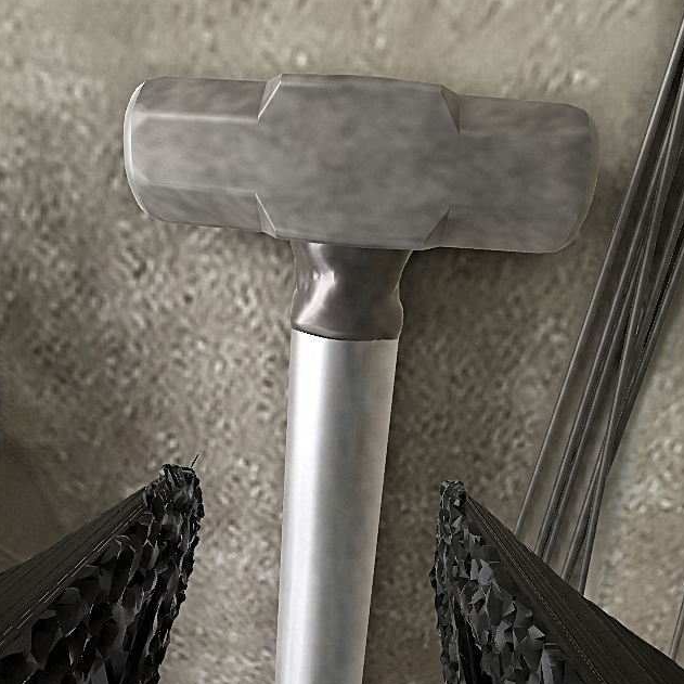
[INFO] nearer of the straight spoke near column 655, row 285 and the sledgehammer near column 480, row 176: The sledgehammer
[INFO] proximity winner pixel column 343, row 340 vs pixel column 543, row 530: Pixel column 343, row 340
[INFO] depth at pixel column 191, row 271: 13.0 centimetres
